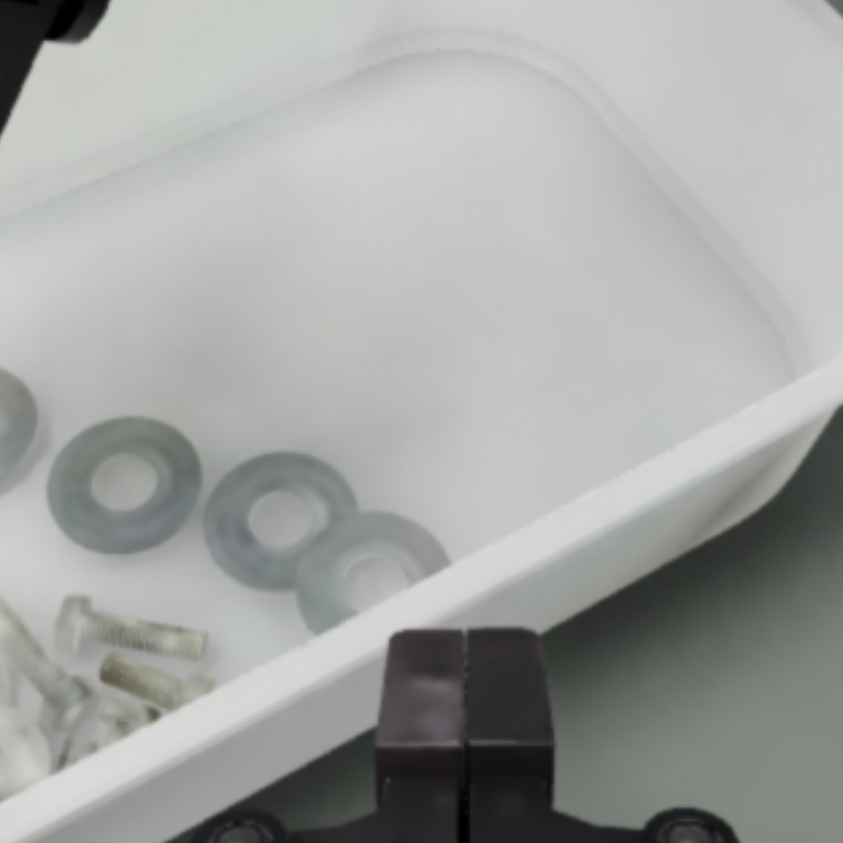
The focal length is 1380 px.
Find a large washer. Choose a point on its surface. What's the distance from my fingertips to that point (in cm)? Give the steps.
Where the fingertips would meet: pixel (464, 680), depth ≈ 14.1 cm
Large washer: pixel (114, 530), depth ≈ 25.8 cm
Forward = object depth − fingertip depth = 25.8 − 14.1 = 11.7 cm
Right of the fingertips ≈ -6.5 cm
Down from the fingertips ≈ -0.9 cm
Distance = √(forward² + right² + down²) = √(11.7² + (-6.5)² + (-0.9)²) = 13.4 cm
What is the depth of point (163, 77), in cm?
29.5
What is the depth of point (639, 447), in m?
0.274
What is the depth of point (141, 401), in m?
0.277
